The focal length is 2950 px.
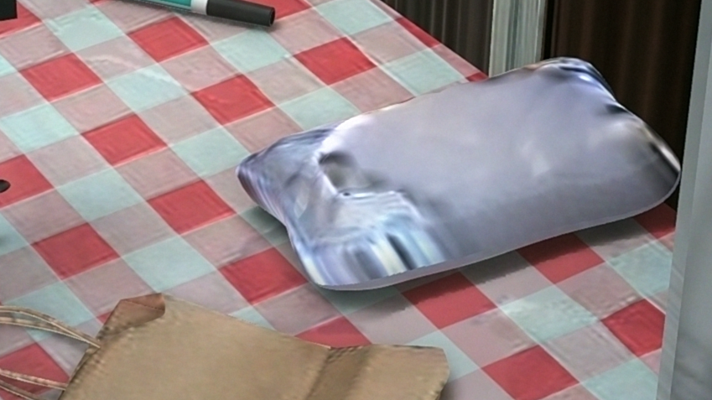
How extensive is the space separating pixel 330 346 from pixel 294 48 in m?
0.304

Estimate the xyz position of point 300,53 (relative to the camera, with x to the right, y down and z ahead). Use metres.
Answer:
(-0.037, -0.097, 1.954)

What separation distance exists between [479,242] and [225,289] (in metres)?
0.154

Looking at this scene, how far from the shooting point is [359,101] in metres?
1.913

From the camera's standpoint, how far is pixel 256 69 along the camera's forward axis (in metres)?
1.939

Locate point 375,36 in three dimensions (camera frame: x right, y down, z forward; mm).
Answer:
(13, -109, 1972)

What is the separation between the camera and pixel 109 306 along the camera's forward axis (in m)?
1.745

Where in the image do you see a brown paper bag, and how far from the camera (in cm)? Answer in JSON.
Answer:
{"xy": [231, 397], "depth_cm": 167.3}

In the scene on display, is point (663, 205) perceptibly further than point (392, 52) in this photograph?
No

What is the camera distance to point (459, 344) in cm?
172.6

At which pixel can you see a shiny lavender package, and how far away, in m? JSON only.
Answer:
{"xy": [351, 196], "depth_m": 1.750}

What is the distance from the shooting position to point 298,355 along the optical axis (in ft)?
5.595

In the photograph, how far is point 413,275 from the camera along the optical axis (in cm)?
174.9

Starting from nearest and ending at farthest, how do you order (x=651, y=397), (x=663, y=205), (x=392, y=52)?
(x=651, y=397)
(x=663, y=205)
(x=392, y=52)

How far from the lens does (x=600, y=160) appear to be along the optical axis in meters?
1.795

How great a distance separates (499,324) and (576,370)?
59 mm

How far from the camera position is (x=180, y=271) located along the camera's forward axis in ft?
5.815

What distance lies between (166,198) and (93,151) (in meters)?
0.067

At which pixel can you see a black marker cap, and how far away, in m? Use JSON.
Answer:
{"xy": [223, 10], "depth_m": 1.972}

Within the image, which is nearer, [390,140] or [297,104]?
[390,140]
